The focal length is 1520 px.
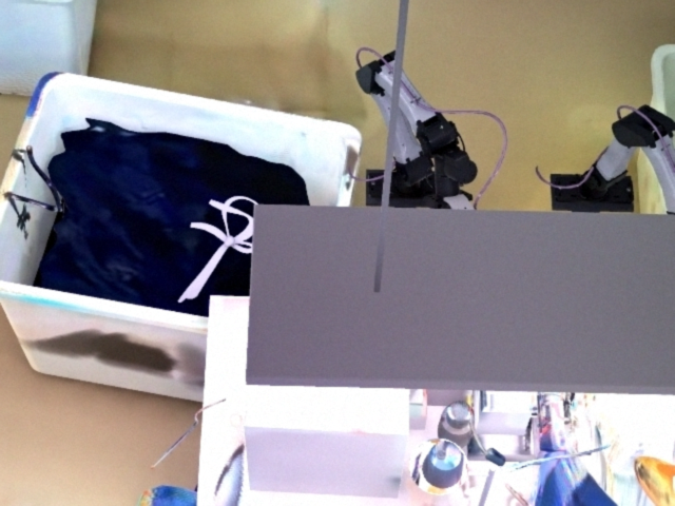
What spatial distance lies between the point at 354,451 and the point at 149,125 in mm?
1429

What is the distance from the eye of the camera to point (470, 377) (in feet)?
6.480

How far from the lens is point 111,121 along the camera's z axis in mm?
4346

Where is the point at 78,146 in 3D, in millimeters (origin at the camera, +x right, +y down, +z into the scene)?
(-734, -304, 4304)

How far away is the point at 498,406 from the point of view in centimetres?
342.6

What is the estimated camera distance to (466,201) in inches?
140.03

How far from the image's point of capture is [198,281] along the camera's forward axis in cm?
410.3

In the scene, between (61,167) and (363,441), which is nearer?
(363,441)

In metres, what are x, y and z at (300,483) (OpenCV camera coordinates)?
(-0.086, 0.528, 3.479)

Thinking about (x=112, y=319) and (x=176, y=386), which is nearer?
(x=112, y=319)

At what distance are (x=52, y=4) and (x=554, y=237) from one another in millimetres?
2700

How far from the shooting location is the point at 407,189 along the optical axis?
12.619ft

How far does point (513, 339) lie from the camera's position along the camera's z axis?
2.002 meters

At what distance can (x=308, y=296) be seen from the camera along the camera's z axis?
2.026 meters

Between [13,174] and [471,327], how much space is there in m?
2.338

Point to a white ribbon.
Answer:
(243, 235)

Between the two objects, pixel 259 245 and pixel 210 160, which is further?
pixel 210 160

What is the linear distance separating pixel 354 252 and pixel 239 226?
7.079ft
